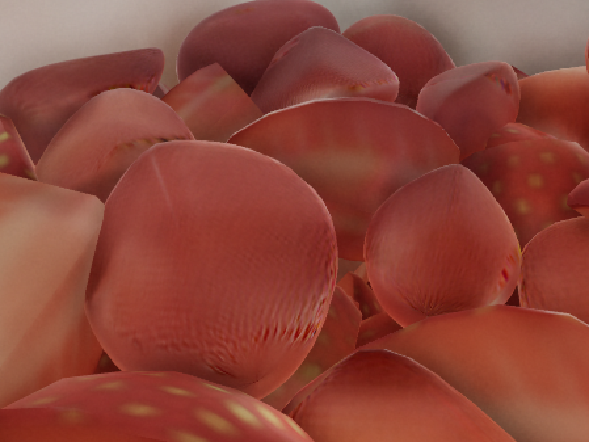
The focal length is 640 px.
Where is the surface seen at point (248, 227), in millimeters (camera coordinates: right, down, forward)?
(-4, 1, 54)

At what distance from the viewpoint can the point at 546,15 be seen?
0.390 ft

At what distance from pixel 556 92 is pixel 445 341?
0.065 metres

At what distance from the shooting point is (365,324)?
0.073 m

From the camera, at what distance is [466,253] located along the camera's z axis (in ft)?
0.191

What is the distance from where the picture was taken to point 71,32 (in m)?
0.102

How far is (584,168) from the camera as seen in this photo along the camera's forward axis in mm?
79

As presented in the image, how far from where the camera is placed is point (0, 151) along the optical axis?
3.03 inches

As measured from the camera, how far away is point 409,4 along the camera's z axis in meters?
0.134

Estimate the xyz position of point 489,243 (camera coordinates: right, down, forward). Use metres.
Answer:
(0.019, 0.002, 0.062)

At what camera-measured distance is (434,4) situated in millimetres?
130

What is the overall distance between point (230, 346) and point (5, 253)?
2.3cm

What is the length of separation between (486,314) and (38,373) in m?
0.037

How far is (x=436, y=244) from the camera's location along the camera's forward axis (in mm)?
58

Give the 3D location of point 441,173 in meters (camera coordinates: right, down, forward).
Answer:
(0.016, -0.005, 0.070)
